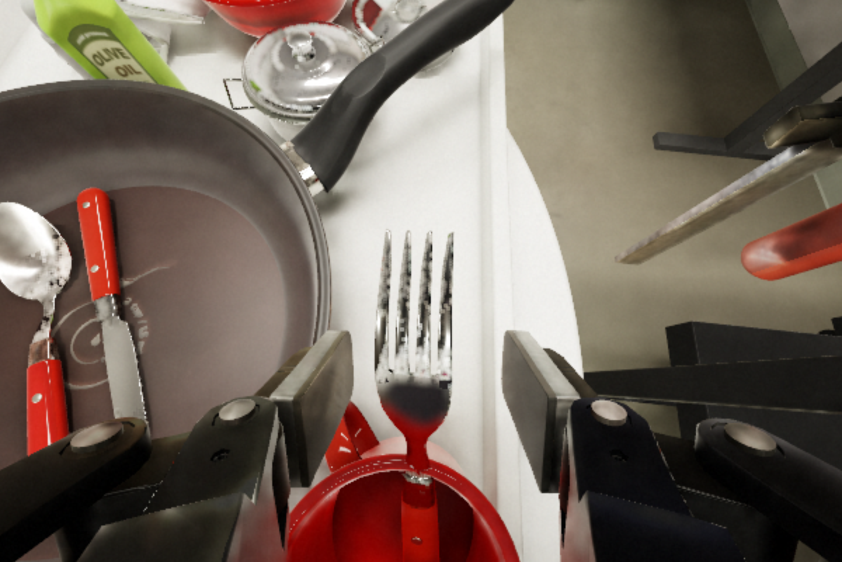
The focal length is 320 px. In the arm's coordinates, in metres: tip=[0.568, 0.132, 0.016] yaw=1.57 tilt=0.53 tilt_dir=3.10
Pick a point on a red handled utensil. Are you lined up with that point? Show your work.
Red handled utensil: at (31, 269)
Where the gripper would land: (425, 369)
Gap right in the image ≈ -0.261 m
Gap up in the image ≈ 0.063 m
Image right, in the arm's axes = (cos(yaw), sin(yaw)) = (cos(1.57), sin(1.57)) = (0.001, 1.000)
Image up, in the arm's axes = (-sin(yaw), cos(yaw)) = (-1.000, 0.001)
Move = gap right · image right + gap up · image up = -0.261 · (0.001, 1.000) + 0.063 · (-1.000, 0.001) = (-0.063, -0.261) m
New position = tip + move = (0.568, 0.132) + (-0.063, -0.261) = (0.505, -0.129) m
Distance to move = √((-0.063)² + (-0.261)²) = 0.268 m
Lined up (within 0.02 m)? 0.268 ≥ 0.02, so no
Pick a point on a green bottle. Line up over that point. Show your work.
Green bottle: at (97, 31)
Where the gripper would land: (425, 369)
Gap right in the image ≈ -0.204 m
Gap up in the image ≈ 0.196 m
Image right, in the arm's axes = (cos(yaw), sin(yaw)) = (cos(1.57), sin(1.57)) = (0.001, 1.000)
Image up, in the arm's axes = (-sin(yaw), cos(yaw)) = (-1.000, 0.001)
Move = gap right · image right + gap up · image up = -0.204 · (0.001, 1.000) + 0.196 · (-1.000, 0.001) = (-0.196, -0.204) m
New position = tip + move = (0.568, 0.132) + (-0.196, -0.204) = (0.372, -0.072) m
Distance to move = √((-0.196)² + (-0.204)²) = 0.283 m
Lined up to begin with (within 0.02 m)? 0.283 ≥ 0.02, so no
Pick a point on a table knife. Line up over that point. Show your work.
Table knife: at (105, 277)
Where the gripper would land: (425, 369)
Gap right in the image ≈ -0.205 m
Gap up in the image ≈ 0.056 m
Image right, in the arm's axes = (cos(yaw), sin(yaw)) = (cos(1.57), sin(1.57)) = (0.001, 1.000)
Image up, in the arm's axes = (-sin(yaw), cos(yaw)) = (-1.000, 0.001)
Move = gap right · image right + gap up · image up = -0.205 · (0.001, 1.000) + 0.056 · (-1.000, 0.001) = (-0.056, -0.205) m
New position = tip + move = (0.568, 0.132) + (-0.056, -0.205) = (0.512, -0.073) m
Distance to move = √((-0.056)² + (-0.205)²) = 0.213 m
Lined up to begin with (within 0.02 m)? 0.213 ≥ 0.02, so no
